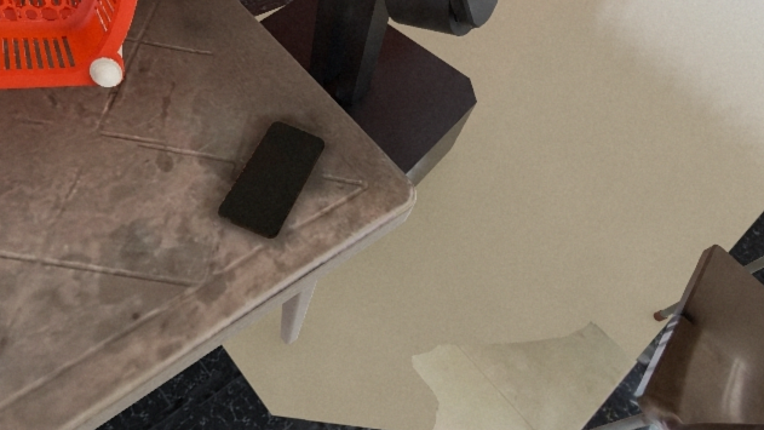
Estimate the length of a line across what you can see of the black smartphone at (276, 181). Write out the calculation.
Real size ≈ 7.6 cm
Edges: (245, 165), (300, 194)
Size in pixels = √((300 − 245)² + (194 − 165)²) = 62 px
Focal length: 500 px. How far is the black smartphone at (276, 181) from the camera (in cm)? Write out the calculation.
Depth = focal length × real size ÷ size in pixels = 500 × 7.6 ÷ 62 = 61.3 cm
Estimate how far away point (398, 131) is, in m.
1.269
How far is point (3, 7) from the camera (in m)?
0.391
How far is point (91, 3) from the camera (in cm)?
40.6
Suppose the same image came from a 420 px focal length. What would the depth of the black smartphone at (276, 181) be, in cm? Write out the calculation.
Depth = focal length × real size ÷ size in pixels = 420 × 7.6 ÷ 62 = 51.5 cm
